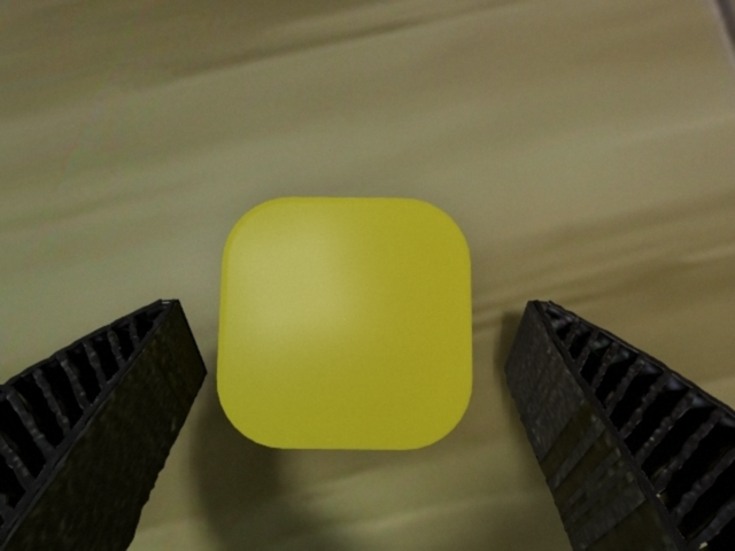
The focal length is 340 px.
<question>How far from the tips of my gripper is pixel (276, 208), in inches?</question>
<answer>1.3 in</answer>
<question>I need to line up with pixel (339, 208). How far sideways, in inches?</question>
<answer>Left by 0.1 in</answer>
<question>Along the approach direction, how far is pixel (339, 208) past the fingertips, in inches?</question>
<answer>0.2 in</answer>
